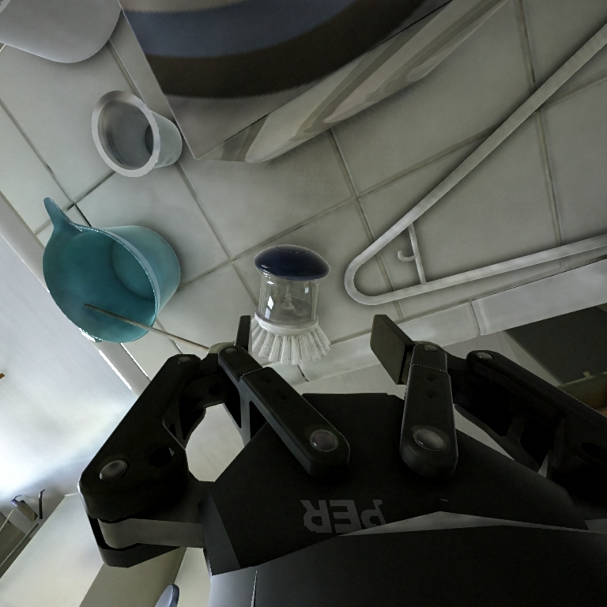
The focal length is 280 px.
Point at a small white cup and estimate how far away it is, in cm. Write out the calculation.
Position in the image: (116, 128)
Edges: (110, 167), (151, 110)
Apparent size = √((151 - 110)² + (167 - 110)²) = 70 px
Physical size ≈ 4.6 cm
Distance = focal length × physical size / apparent size = 280 × 4.6 / 70 = 18.4 cm
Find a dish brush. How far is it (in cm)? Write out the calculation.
Position in the image: (279, 310)
Edges: (290, 245), (291, 365)
Apparent size = √((291 - 290)² + (365 - 245)²) = 120 px
Physical size ≈ 8.6 cm
Distance = focal length × physical size / apparent size = 280 × 8.6 / 120 = 20.1 cm
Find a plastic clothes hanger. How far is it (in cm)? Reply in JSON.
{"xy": [595, 243], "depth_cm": 18.4}
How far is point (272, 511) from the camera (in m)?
0.058
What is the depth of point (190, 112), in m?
0.087
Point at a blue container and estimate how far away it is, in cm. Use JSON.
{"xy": [79, 259], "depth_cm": 23.7}
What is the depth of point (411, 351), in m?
0.123
